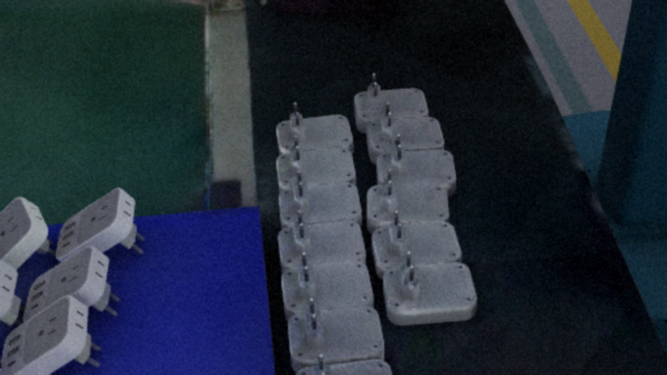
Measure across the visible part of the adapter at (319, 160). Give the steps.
Actual size ≈ 8.4 cm
Endpoints: (276, 165), (351, 157)
Size in the image = √((351 - 276)² + (165 - 157)²) = 75 px
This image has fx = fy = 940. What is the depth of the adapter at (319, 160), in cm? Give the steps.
Depth = focal length × actual size / size in the image = 940 × 8.4 / 75 = 105.3 cm
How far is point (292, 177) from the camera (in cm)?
103.0
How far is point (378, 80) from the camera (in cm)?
120.4
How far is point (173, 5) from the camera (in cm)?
137.4
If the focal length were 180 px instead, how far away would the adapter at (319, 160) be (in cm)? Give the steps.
Depth = focal length × actual size / size in the image = 180 × 8.4 / 75 = 20.2 cm
